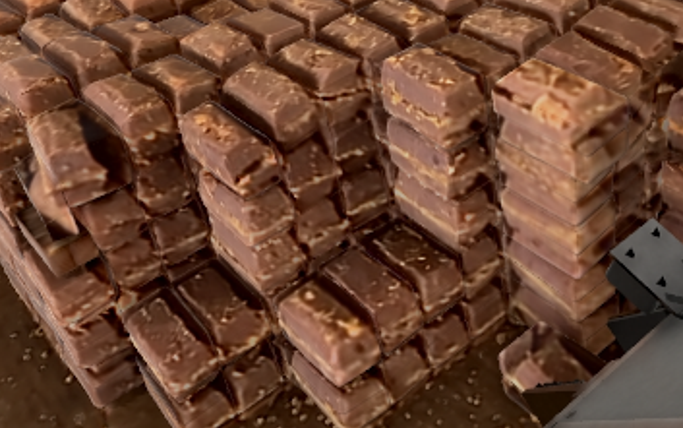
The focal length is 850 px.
Of the pair point (x=271, y=161) and point (x=676, y=291), the one farther out is point (x=271, y=161).
From where the picture was taken, the brown block located at (x=376, y=297) is about 43.9 cm away.
From the camera's viewpoint, the farther of point (x=509, y=95) and point (x=424, y=336) is point (x=424, y=336).
The depth at point (x=386, y=95) is 44.1 cm.
Point (x=395, y=57) lies at roughly 43.4 cm from the camera.
As far as I can tell, point (x=442, y=283) is 45.2 cm from the camera.
